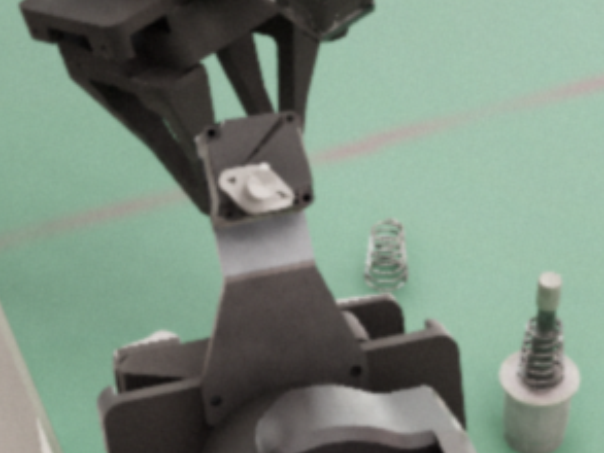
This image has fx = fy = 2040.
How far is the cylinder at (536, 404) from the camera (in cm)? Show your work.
Actual size ≈ 2.6 cm
Edge pixels: (503, 400), (570, 409)
Size in pixels = √((570 - 503)² + (409 - 400)²) = 68 px
Depth = focal length × actual size / size in pixels = 2040 × 2.6 / 68 = 78.0 cm
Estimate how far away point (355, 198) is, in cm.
89.4
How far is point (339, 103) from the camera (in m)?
0.94
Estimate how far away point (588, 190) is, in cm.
90.0
